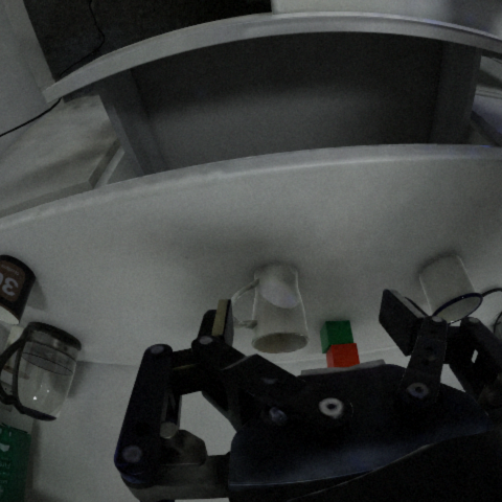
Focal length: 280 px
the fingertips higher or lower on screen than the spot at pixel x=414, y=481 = higher
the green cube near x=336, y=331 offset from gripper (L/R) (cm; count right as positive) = 13.0
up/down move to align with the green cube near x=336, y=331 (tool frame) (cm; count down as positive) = 20.9
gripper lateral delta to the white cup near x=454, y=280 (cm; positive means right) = 26.2
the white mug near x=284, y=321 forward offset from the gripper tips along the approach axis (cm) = 13.2
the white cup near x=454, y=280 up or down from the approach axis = down
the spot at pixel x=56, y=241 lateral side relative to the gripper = left
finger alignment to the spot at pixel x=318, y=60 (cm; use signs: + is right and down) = 6.6, -24.4
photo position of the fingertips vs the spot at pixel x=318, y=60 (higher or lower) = lower
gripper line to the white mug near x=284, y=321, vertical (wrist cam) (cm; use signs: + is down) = 9.1
